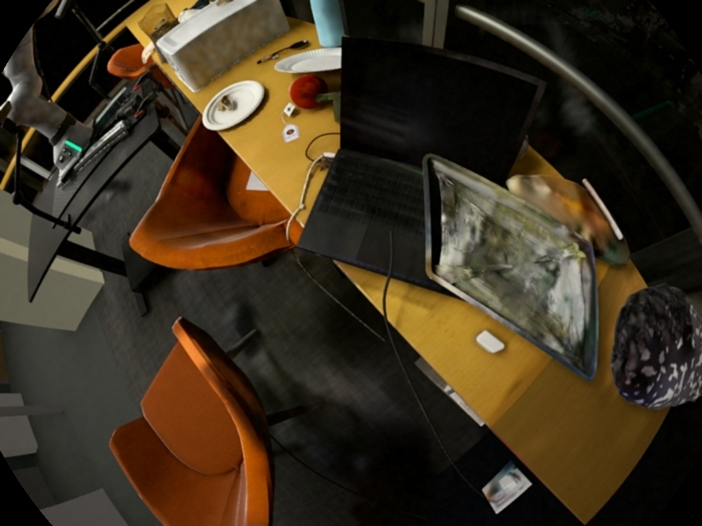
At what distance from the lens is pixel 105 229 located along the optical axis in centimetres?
151.1

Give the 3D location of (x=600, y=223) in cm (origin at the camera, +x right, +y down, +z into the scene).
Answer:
(45.7, -7.2, 35.2)

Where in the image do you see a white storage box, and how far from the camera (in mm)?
[221, 26], 495 mm

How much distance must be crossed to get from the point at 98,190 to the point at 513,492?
159.7cm

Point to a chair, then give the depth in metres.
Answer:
(174, 460), 0.627 metres

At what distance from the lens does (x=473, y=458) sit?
2.809ft

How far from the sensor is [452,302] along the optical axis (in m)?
0.401

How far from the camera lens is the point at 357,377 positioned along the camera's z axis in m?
1.086

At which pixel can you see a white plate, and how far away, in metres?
[251,100], 0.562 metres

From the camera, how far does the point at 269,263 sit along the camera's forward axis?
1.256 meters

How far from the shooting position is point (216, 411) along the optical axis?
0.656 m

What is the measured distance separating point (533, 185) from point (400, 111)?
260 mm

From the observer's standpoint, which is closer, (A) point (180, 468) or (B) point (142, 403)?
(A) point (180, 468)

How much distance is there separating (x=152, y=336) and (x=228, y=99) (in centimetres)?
135.6

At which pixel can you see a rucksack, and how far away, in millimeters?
(649, 333), 244 millimeters

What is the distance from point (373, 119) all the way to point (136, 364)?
1.772 meters

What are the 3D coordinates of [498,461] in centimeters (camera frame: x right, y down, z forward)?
(54.2, 73.0, 71.5)

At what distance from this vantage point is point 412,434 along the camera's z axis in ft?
3.265

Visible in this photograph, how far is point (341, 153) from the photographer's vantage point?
471 mm

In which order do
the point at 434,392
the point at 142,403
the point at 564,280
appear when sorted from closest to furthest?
the point at 564,280 < the point at 142,403 < the point at 434,392

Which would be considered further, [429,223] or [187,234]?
[187,234]
